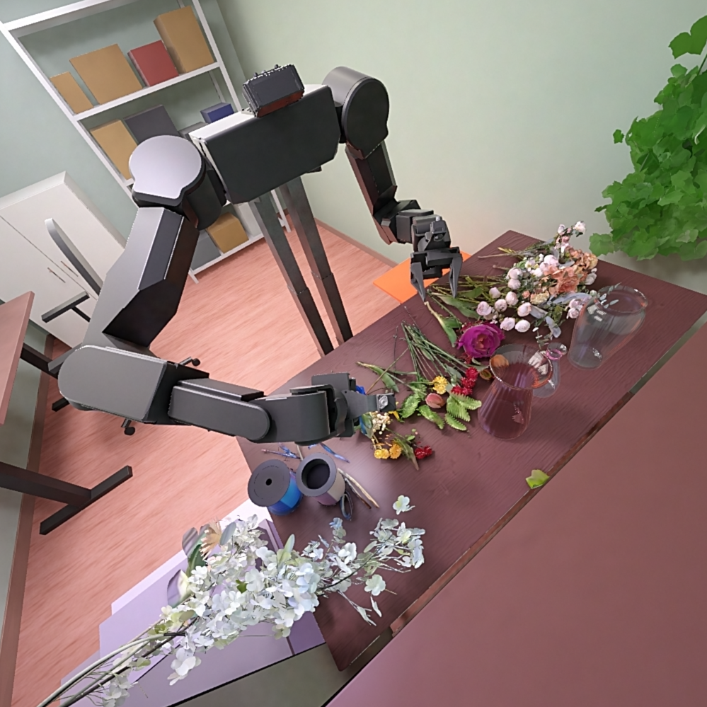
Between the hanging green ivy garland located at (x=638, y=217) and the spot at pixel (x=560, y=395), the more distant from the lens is the hanging green ivy garland located at (x=638, y=217).
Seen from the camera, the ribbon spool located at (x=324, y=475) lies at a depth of 62.2 cm.
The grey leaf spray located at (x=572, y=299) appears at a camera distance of 70.2 cm.
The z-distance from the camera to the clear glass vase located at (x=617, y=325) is 58.5 cm.
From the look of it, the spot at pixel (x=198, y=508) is 151.0 cm from the camera.
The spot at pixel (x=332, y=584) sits 41.7 cm from the camera.
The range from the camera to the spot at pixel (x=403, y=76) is 136.7 cm.
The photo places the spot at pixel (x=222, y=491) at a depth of 153.9 cm.
